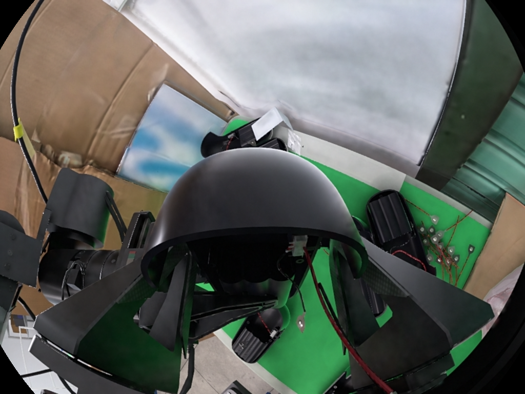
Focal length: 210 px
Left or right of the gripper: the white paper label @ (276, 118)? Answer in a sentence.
The lateral correction needed for the white paper label @ (276, 118) is to the right.
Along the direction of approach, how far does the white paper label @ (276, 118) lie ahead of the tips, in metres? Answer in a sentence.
Measured along the approach axis, the fingertips are short of the white paper label @ (276, 118) by 0.27 m.
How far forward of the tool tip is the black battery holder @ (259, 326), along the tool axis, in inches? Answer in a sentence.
Depth-wise, along the approach, the black battery holder @ (259, 326) lies in front of the fingers by 2 in.
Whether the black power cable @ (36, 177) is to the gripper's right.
No
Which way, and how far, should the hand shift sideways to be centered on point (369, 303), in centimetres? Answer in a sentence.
Compared with the fingertips, point (369, 303) sits off to the side by 13 cm to the right.
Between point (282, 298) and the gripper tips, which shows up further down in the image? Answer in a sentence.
In the image, point (282, 298) appears further down.
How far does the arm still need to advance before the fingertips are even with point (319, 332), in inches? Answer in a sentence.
Along where the gripper points, the separation between its tips and point (319, 332) is 1 in.
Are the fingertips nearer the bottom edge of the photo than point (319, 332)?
No.
